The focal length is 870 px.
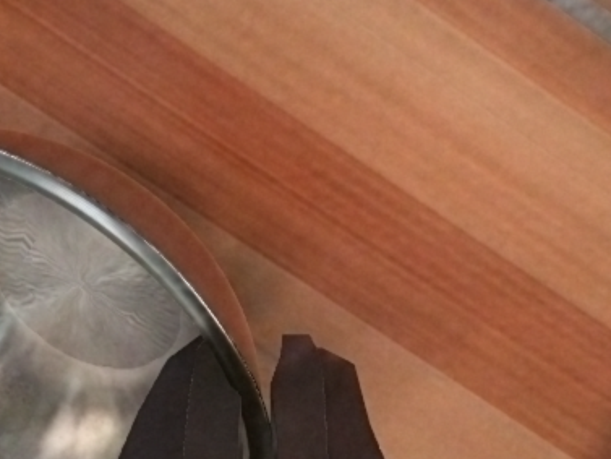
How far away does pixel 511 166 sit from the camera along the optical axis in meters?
0.140

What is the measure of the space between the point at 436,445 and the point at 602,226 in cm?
6.5

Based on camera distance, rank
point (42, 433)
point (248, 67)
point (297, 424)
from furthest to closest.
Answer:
point (42, 433) → point (248, 67) → point (297, 424)

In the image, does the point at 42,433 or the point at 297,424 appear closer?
the point at 297,424

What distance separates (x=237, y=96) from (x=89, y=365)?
6.6 centimetres

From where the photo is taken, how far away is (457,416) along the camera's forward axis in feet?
0.581

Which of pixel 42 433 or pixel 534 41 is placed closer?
pixel 534 41

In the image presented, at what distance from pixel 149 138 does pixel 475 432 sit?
0.088m

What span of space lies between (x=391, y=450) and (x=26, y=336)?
0.262ft

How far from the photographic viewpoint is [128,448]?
0.114 meters

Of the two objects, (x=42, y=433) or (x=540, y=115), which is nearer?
(x=540, y=115)

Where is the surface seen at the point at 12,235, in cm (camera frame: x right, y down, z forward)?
(-5.5, 0.1, 16.1)

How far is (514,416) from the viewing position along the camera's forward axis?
17.3 centimetres

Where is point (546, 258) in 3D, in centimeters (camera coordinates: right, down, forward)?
(4.1, 0.5, 14.9)

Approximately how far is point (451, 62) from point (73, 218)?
2.80 inches

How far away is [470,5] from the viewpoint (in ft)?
0.414

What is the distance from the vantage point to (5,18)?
149 millimetres

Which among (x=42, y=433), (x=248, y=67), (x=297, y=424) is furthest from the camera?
(x=42, y=433)

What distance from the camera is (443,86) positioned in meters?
0.135

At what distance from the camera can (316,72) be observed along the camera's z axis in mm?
139

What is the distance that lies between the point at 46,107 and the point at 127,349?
4.9 centimetres

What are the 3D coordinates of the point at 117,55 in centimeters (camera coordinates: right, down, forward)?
(-3.2, -3.0, 14.7)

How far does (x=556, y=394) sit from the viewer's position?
167 mm
